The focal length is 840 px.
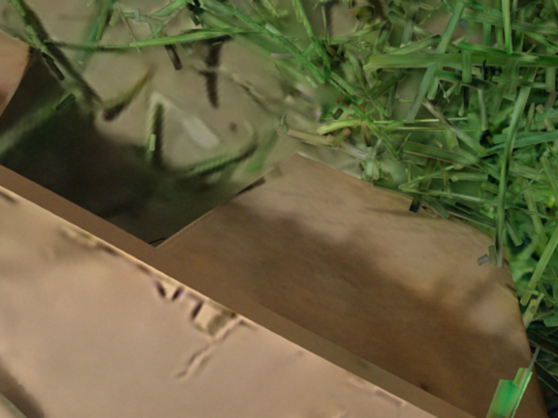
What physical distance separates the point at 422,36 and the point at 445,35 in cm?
1.5

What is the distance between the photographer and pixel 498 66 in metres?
0.510

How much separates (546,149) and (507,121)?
3.0 centimetres

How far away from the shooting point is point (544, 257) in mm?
491

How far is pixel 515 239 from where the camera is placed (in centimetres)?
50.9

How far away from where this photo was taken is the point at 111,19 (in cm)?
50.3

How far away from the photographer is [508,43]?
478mm

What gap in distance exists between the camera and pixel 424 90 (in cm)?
49.6

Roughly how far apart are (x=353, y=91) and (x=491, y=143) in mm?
93

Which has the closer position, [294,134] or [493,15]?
[493,15]

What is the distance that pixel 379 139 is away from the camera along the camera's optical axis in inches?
20.24

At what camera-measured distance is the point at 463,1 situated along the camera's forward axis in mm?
483

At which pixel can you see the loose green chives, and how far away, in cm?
(531, 153), 52.3 cm

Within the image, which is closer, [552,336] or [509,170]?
[552,336]

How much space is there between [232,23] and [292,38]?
1.51 inches

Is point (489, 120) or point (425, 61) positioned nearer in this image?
point (425, 61)

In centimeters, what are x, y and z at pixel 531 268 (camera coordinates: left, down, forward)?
(-15.3, 3.6, 51.5)

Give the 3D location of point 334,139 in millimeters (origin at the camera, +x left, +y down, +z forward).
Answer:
(-34, -42, 515)
